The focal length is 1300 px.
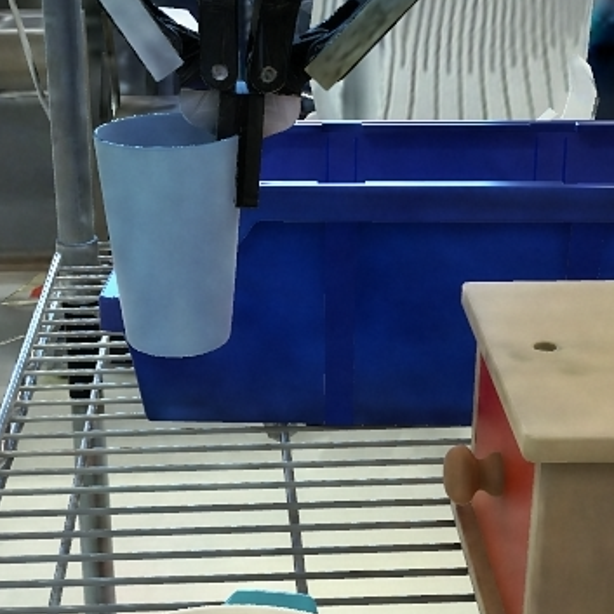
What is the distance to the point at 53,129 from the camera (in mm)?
902

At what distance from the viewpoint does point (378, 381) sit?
0.67 metres

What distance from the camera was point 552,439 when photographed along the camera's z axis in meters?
0.43

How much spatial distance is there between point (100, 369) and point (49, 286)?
140 mm

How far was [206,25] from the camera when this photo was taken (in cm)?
40.1

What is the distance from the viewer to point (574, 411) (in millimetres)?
448

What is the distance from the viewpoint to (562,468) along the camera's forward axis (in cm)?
44.1

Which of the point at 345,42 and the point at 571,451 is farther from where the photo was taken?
the point at 571,451

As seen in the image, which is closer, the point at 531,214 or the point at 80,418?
the point at 531,214

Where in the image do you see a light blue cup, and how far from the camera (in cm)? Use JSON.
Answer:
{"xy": [174, 266], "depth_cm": 42.0}

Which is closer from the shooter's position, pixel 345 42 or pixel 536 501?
pixel 345 42

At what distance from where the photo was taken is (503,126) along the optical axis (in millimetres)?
730

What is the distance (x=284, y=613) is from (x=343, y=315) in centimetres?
24.8

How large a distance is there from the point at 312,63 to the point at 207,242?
6.6 cm

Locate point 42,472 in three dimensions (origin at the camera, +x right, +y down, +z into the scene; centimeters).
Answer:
(-13.1, 8.2, 63.8)

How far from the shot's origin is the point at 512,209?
616 mm

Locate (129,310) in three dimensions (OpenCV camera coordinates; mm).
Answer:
(-59, 1, 434)

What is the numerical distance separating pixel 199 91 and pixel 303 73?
3.4 cm
